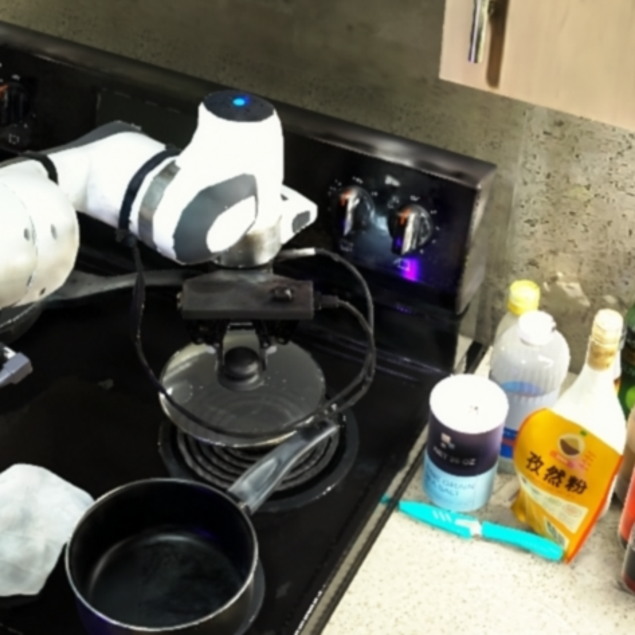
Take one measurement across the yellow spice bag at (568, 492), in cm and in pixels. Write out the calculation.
True size ≈ 11.1 cm
Edges: (512, 461), (601, 510)
Apparent size = √((601 − 512)² + (510 − 461)²) = 102 px
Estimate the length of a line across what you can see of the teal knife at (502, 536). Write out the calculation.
True size ≈ 19.1 cm
Edges: (398, 508), (562, 553)
Apparent size = √((562 − 398)² + (553 − 508)²) = 170 px
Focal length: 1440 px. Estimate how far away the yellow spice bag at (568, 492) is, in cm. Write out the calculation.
Depth = focal length × true size / apparent size = 1440 × 11.1 / 102 = 156.7 cm
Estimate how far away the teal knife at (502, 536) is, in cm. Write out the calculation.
Depth = focal length × true size / apparent size = 1440 × 19.1 / 170 = 161.8 cm
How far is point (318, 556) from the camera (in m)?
1.567
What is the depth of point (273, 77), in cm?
177.7
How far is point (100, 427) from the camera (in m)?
1.709
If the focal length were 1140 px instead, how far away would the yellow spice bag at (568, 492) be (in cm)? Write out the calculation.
Depth = focal length × true size / apparent size = 1140 × 11.1 / 102 = 124.1 cm
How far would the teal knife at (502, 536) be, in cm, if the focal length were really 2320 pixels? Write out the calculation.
Depth = focal length × true size / apparent size = 2320 × 19.1 / 170 = 260.7 cm
